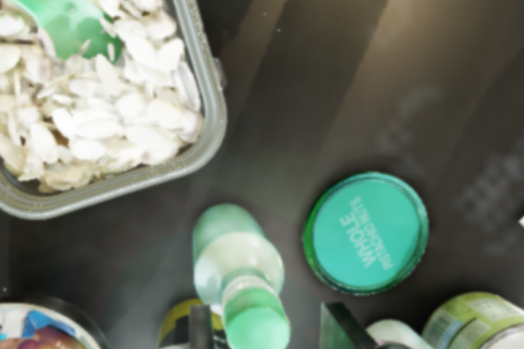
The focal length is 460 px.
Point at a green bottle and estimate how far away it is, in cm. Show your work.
Pixel: (235, 248)
Opposite edges: (194, 274), (273, 244)
Size in pixels = √((273 - 194)² + (274 - 244)²) = 85 px
Actual size ≈ 4.3 cm
Depth = focal length × actual size / size in pixels = 460 × 4.3 / 85 = 23.3 cm
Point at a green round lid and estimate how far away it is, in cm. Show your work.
Pixel: (364, 247)
Opposite edges: (320, 277), (410, 187)
Size in pixels = √((410 - 320)² + (277 - 187)²) = 127 px
Actual size ≈ 9.1 cm
Depth = focal length × actual size / size in pixels = 460 × 9.1 / 127 = 33.0 cm
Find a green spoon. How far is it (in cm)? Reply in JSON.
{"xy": [63, 38], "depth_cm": 26.3}
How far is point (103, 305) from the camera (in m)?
0.342
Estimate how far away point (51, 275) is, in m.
0.333
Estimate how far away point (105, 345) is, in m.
0.291
